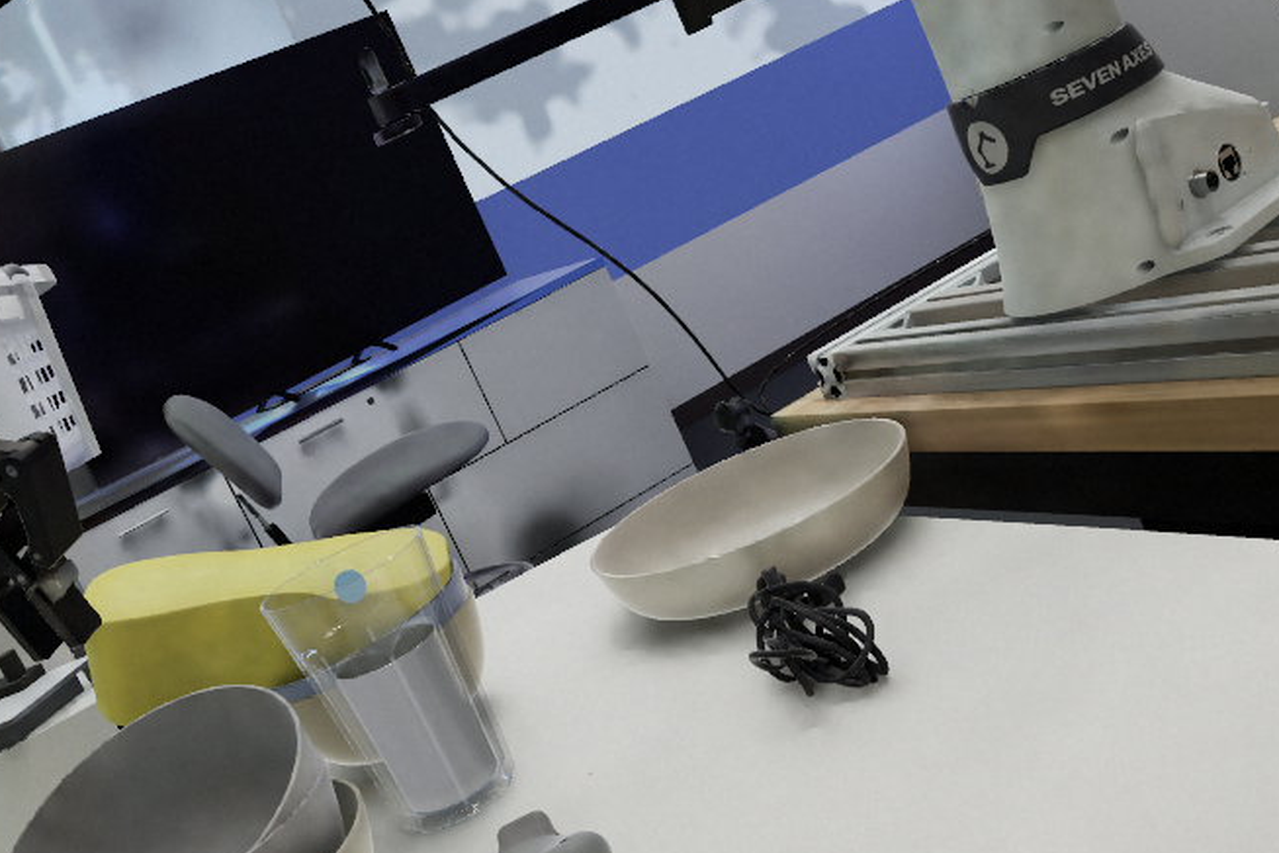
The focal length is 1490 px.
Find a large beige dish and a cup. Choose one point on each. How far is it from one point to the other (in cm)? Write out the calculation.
Large beige dish: pixel (832, 509), depth ≈ 86.3 cm
Cup: pixel (409, 685), depth ≈ 76.8 cm
Difference in the image plane ≈ 25.0 cm
Depth difference = 86.3 - 76.8 = 9.5 cm
Total distance = √(difference in the image plane² + depth difference²) = √(25.0² + 9.5²) = 26.7 cm
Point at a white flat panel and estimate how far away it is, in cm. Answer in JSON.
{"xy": [0, 720], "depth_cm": 182.4}
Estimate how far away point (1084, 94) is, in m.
0.867
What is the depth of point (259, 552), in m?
0.948
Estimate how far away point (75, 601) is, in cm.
72.9
